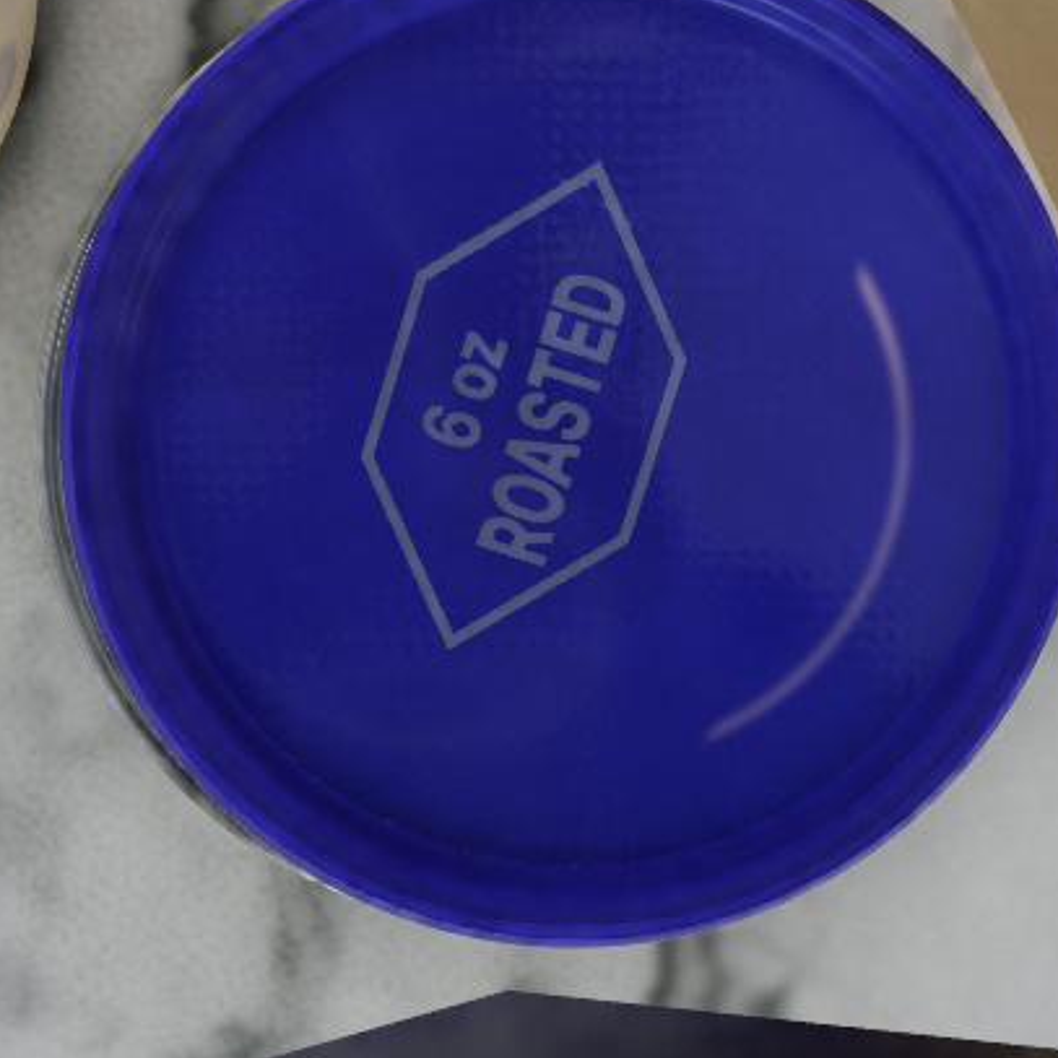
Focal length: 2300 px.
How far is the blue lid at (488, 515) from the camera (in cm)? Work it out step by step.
Real size: about 8.6 cm
Edge pixels: (209, 795), (941, 62)
Size in the image = sqrt((941 - 209)^2 + (795 - 62)^2) = 1036 px
Distance from the camera = focal length * real size / size in the image = 2300 * 8.6 / 1036 = 19.1 cm
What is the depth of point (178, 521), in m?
0.193
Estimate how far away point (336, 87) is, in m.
0.190
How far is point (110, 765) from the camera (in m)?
0.262
